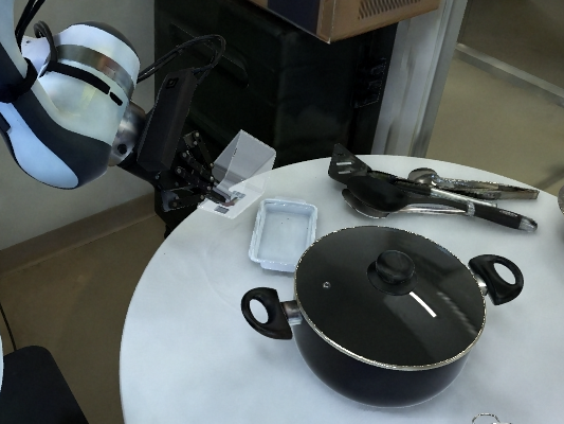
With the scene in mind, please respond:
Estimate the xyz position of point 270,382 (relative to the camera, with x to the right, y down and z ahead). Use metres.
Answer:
(-0.015, 0.221, 0.780)

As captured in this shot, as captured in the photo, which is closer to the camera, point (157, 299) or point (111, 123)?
point (111, 123)

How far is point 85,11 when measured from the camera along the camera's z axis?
5.198 feet

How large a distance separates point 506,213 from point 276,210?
39.9 centimetres

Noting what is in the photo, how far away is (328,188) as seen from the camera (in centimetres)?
111.4

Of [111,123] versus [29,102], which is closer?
[29,102]

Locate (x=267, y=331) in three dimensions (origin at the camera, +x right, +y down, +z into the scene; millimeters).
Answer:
(-18, 141, 708)

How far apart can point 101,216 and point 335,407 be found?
1.43 meters

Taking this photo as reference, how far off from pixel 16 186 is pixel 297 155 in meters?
0.87

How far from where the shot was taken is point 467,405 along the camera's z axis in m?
0.78

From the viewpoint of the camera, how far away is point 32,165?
59.2cm

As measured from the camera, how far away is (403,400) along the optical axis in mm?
723

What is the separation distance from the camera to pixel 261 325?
0.71 metres

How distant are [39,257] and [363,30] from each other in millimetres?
1300

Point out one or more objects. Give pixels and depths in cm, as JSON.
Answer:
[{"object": "white rectangular tray", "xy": [273, 240], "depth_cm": 98.8}, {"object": "clear plastic container", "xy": [238, 163], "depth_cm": 83.3}, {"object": "slotted turner", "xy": [356, 162], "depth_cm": 111.7}, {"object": "black pot", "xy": [378, 389], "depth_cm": 71.0}, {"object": "steel spoon", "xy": [417, 172], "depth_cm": 112.1}]

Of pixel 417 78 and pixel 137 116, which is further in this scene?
pixel 417 78

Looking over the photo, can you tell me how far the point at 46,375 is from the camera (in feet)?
2.13

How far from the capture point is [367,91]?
1415 mm
